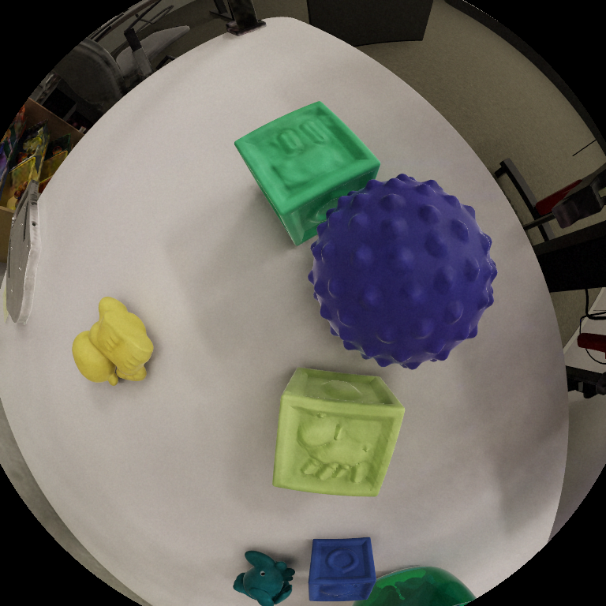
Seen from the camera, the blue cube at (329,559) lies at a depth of 11.4 centimeters.
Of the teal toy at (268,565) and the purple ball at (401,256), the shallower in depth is the purple ball.
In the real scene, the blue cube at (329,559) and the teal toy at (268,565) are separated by 7.2 centimeters, point to point.
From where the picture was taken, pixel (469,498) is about 12.7 centimeters away.
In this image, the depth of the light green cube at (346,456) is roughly 9.0 centimeters.
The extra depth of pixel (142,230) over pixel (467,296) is 10.1 centimeters.
